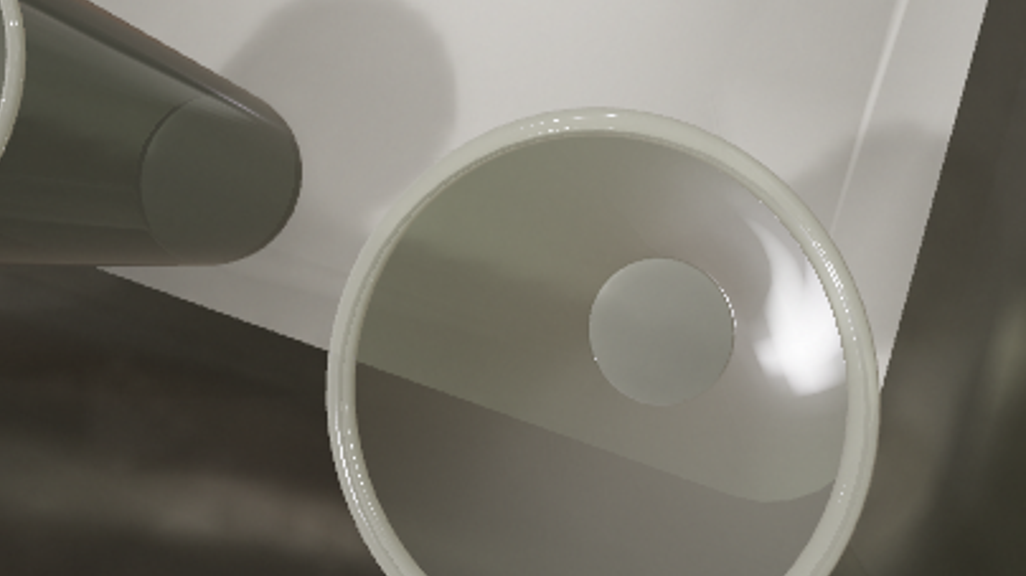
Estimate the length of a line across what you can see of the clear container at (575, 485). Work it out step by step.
Real size ≈ 4.9 cm
Opposite edges: (327, 379), (878, 379)
Size in the image = 878 − 327 = 551 px
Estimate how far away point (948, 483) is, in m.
0.200
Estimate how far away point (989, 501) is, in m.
0.177
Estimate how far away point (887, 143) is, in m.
0.263
